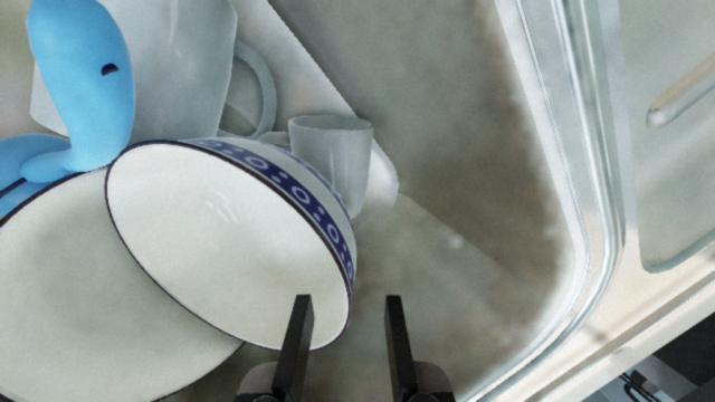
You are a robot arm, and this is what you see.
Q: how far away is point column 516, row 45 from the camera in this shot
In centimeters, please.
A: 5.2
Q: Which one is farther, camera-wise: point column 571, row 116 or the blue patterned white bowl at column 247, row 220?
A: blue patterned white bowl at column 247, row 220
Q: Compute the depth of point column 148, row 355 in camera coordinates. In centimeters, please.
A: 16.0
Q: Point column 98, row 201 — depth, in centimeters?
A: 15.0
Q: Give the depth of point column 468, row 248 relative to the camera. In centimeters, please.
A: 15.7
Q: Please verify whether the lens is less than 7 centimetres from point column 31, row 57. Yes or no?
A: No.
Q: How far off is point column 455, row 298 from whoever took this picture, in centimeters?
A: 15.3
